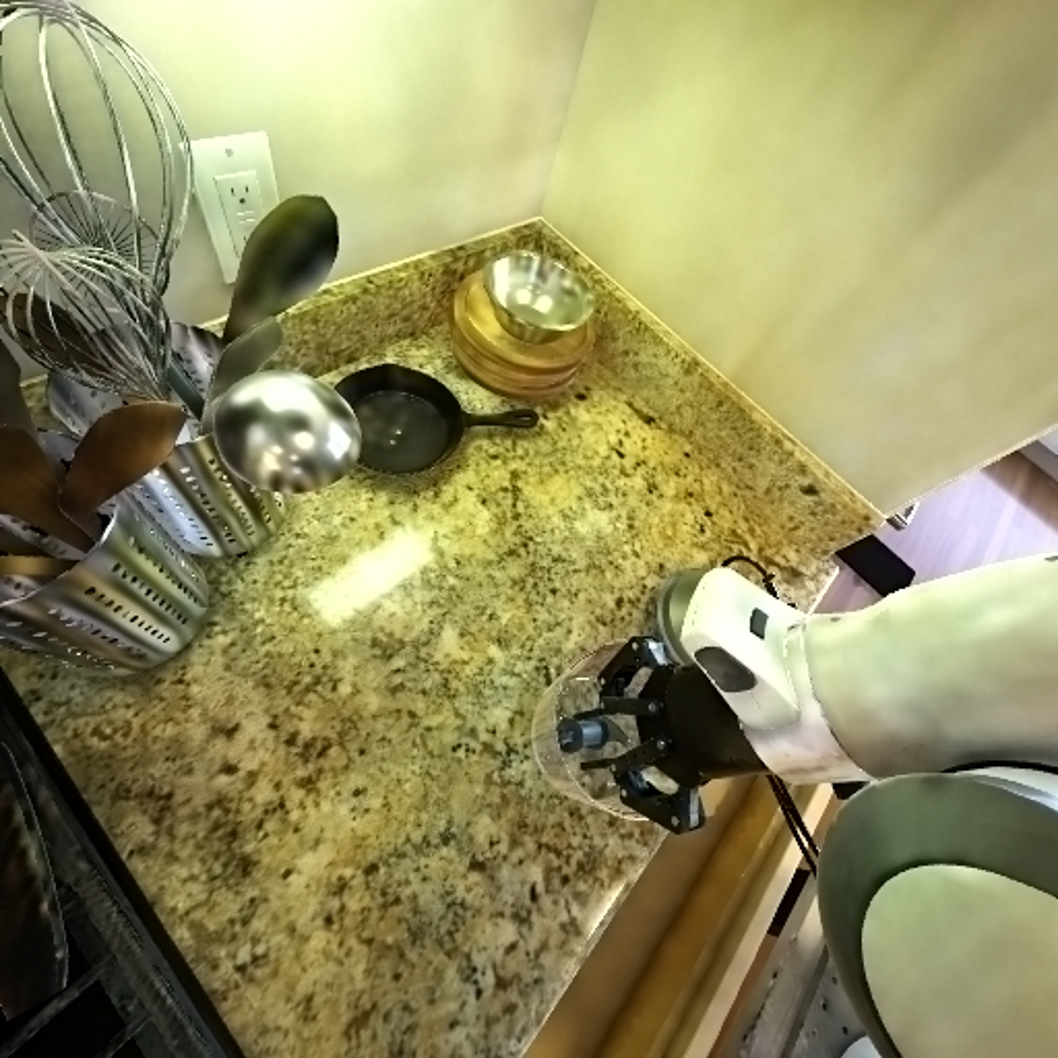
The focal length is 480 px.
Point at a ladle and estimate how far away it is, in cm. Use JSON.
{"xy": [275, 422], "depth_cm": 27.7}
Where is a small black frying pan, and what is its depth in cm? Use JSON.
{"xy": [420, 412], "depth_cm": 60.2}
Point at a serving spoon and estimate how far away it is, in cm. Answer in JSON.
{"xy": [288, 242], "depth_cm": 31.9}
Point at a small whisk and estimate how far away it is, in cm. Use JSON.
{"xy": [77, 251], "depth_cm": 24.4}
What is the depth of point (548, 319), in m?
0.635
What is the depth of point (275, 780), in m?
0.397
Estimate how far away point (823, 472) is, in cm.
59.7
